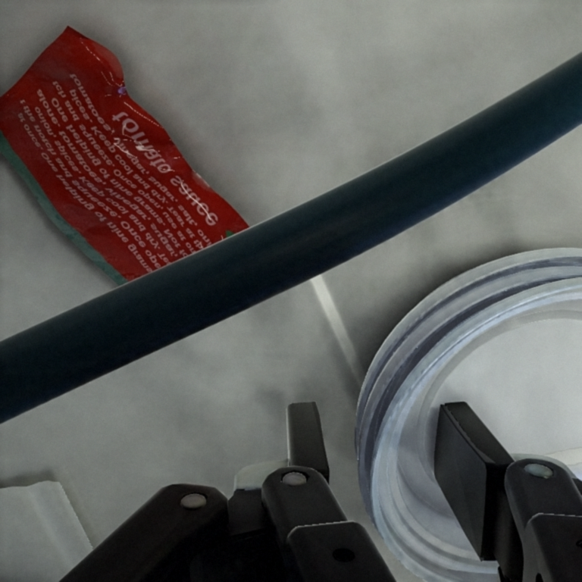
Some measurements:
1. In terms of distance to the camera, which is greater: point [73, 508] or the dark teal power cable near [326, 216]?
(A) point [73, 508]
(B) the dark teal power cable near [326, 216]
(A) point [73, 508]
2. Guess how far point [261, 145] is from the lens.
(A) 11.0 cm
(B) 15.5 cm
(B) 15.5 cm
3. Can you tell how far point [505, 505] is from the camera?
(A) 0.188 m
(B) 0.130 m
(B) 0.130 m
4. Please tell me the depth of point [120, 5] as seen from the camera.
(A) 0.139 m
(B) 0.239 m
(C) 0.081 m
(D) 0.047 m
(A) 0.139 m
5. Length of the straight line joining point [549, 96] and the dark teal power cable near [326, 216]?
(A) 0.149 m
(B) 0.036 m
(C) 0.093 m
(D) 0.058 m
(B) 0.036 m
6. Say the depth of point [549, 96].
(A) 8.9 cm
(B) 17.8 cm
(A) 8.9 cm
